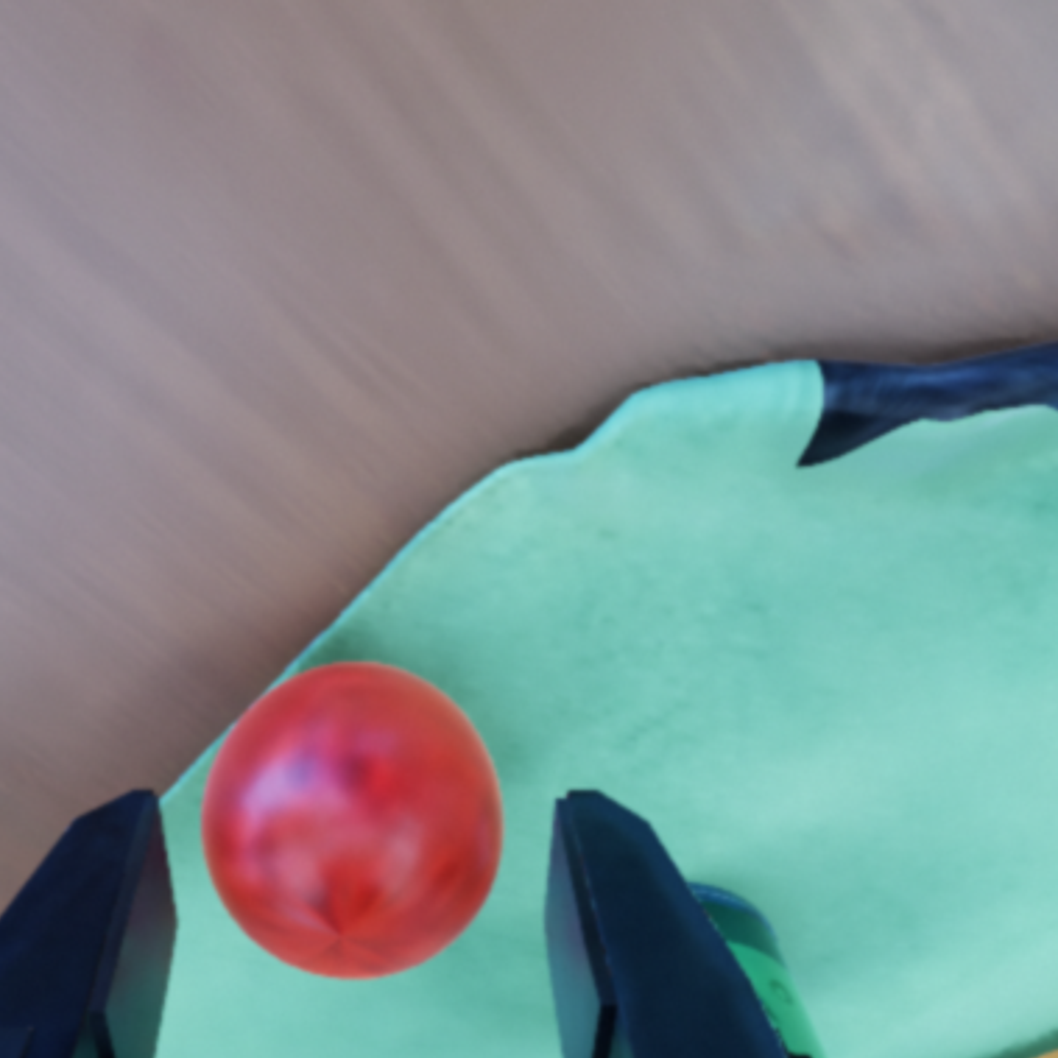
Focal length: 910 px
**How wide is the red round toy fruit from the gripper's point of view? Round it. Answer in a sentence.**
A grasp on the red round toy fruit requires a jaw opening of about 0.04 m.

